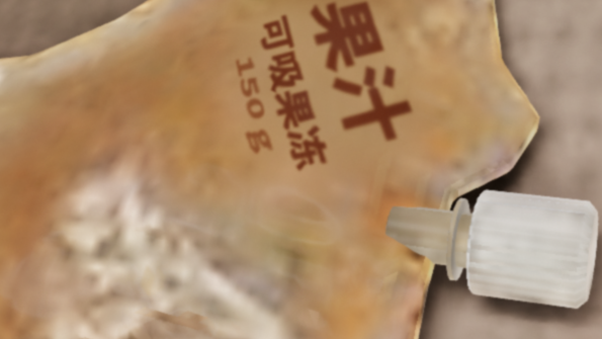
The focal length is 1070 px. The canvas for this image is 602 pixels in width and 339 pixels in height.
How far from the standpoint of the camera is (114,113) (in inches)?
8.48

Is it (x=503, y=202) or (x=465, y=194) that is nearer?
(x=503, y=202)

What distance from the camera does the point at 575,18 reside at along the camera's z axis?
21.9 cm

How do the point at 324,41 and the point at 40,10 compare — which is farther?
the point at 40,10

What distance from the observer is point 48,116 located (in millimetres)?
224

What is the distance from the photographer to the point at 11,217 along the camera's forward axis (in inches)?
8.01

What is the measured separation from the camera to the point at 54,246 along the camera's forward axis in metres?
0.20

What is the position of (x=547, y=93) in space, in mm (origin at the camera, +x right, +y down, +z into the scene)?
(50, -15, 212)

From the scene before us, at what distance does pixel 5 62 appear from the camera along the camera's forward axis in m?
0.24

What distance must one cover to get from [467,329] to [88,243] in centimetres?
7.1

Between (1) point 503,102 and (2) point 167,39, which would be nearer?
(1) point 503,102

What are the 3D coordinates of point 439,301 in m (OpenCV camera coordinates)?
(0.026, 0.024, 0.196)

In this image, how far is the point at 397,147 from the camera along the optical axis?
0.20 m

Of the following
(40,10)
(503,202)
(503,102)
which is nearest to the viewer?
(503,202)

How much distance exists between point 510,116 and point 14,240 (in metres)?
0.10

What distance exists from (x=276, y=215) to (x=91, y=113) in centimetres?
5.2

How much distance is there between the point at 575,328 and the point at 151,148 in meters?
0.09

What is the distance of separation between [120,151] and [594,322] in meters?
0.09

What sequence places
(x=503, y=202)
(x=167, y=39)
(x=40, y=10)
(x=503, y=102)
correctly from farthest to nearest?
(x=40, y=10) > (x=167, y=39) > (x=503, y=102) > (x=503, y=202)

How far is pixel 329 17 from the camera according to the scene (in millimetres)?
217

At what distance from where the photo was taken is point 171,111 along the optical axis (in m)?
0.21

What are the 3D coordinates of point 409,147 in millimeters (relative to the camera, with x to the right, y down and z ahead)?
(20, -4, 198)
